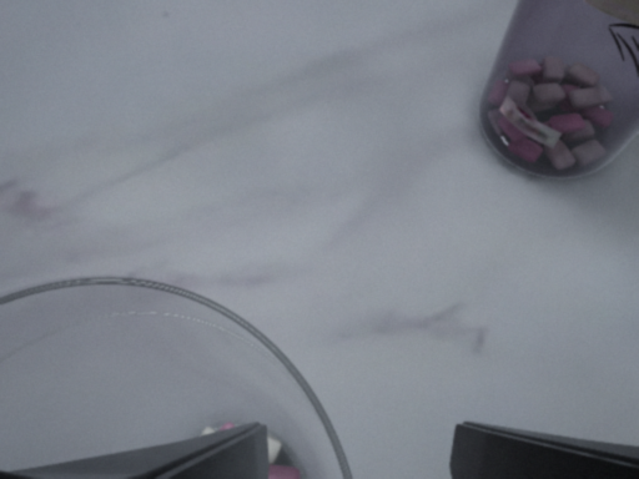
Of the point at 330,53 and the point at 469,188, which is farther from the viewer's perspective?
the point at 330,53

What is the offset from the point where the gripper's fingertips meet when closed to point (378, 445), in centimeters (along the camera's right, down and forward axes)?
(1.8, 5.0, 12.5)

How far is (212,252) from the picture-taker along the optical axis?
0.259 m

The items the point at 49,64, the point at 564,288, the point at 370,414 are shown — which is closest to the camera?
the point at 370,414

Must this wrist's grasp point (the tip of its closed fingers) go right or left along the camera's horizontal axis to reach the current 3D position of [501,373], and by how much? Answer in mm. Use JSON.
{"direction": "right", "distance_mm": 73}

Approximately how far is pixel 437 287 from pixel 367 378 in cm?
5.5

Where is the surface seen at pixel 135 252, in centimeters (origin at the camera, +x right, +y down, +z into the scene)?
(-9.1, 0.6, 25.9)

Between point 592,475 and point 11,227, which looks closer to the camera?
point 592,475

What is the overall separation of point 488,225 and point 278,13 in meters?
0.180

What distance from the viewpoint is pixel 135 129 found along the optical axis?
0.289 meters

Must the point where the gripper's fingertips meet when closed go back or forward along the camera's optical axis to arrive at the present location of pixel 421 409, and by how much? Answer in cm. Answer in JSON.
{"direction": "forward", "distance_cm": 13.1}

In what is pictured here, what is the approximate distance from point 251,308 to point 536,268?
0.138 m

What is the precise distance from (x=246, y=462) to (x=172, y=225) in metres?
0.207

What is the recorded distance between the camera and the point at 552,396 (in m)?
0.231

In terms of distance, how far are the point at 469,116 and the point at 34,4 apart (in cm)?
27.3

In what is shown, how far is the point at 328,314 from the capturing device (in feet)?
0.807

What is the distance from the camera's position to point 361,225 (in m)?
0.264

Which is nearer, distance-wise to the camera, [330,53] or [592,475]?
[592,475]

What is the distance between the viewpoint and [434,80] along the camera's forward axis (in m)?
0.301

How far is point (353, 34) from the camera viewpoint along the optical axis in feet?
1.033

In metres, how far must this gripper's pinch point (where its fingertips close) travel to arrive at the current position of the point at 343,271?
0.158

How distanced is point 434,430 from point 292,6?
0.834ft

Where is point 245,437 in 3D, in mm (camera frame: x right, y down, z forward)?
(-10, 27, 71)

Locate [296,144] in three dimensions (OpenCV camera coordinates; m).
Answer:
(-0.012, -0.051, 0.284)

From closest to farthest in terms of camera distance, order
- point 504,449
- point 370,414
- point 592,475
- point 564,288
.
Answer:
point 592,475, point 504,449, point 370,414, point 564,288

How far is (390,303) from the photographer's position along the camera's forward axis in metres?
0.248

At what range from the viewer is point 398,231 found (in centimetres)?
26.3
